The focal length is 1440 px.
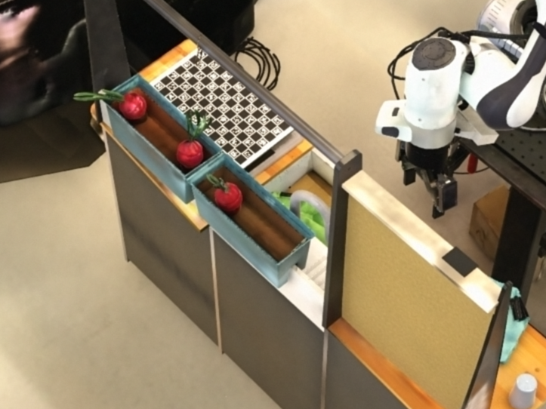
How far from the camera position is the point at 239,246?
275.9cm

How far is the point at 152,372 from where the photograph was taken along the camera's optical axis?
3.335 metres

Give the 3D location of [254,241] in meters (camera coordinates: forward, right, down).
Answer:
(2.675, -0.035, 0.068)

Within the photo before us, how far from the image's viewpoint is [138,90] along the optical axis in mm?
2905

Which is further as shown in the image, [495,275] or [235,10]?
[235,10]

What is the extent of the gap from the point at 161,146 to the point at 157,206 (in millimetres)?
265

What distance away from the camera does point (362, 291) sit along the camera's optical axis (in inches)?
102.53

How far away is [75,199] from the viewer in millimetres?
3610

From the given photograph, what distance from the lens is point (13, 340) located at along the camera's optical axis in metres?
3.385

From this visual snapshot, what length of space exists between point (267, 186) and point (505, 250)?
555 millimetres

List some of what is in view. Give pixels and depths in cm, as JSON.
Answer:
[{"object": "light blue cup", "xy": [519, 396], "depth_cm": 261.5}, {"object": "red radish", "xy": [192, 156], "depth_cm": 278.3}]

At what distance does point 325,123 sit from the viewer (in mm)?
3739

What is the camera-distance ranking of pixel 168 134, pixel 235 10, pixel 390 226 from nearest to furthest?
pixel 390 226, pixel 168 134, pixel 235 10

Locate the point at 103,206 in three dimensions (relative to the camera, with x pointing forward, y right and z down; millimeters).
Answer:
(3598, -423, 5)

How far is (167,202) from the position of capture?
9.957ft

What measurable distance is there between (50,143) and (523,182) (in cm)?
141.2

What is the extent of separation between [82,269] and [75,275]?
2.4 cm

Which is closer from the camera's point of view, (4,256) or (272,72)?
(4,256)
